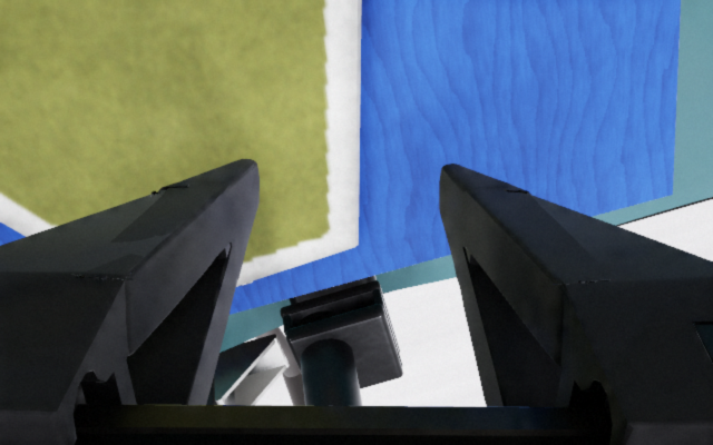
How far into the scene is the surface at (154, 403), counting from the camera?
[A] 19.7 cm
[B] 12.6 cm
B
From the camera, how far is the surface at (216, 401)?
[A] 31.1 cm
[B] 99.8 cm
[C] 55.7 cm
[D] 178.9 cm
A
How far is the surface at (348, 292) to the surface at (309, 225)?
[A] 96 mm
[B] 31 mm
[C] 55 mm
A
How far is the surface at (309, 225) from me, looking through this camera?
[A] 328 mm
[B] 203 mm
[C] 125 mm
B
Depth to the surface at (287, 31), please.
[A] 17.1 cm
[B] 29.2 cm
A
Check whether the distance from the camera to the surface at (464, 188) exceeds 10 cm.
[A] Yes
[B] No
A
